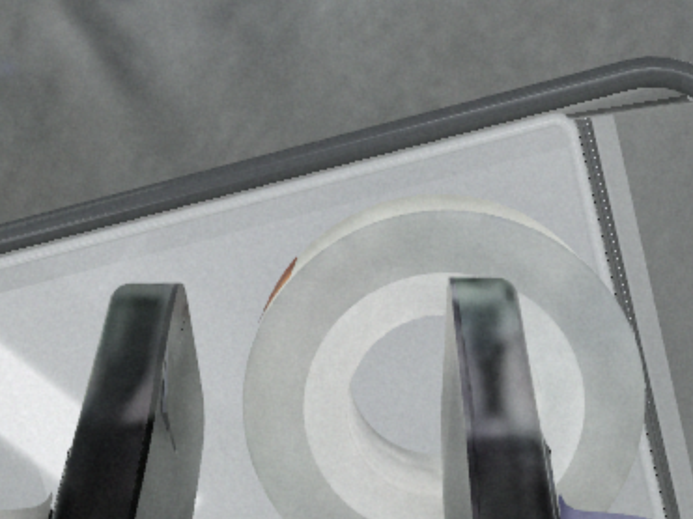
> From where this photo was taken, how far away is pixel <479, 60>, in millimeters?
163mm
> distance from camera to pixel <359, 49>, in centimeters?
16cm
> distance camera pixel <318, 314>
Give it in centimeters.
15cm
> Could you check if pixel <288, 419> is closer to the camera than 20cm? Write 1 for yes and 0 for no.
1
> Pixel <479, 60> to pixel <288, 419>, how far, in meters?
0.06m
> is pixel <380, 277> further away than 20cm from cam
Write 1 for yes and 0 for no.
0
